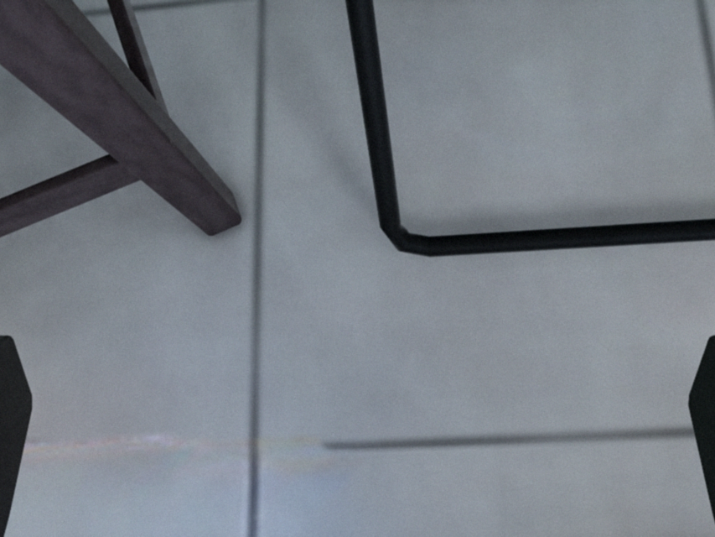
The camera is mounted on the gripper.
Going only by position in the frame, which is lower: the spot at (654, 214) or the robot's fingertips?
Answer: the robot's fingertips
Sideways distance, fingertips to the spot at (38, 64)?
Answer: left: 187 millimeters
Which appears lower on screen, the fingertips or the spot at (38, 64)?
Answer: the fingertips
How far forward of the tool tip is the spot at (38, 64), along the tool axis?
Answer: around 375 millimeters
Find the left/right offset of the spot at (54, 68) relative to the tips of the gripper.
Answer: left: 180 millimeters
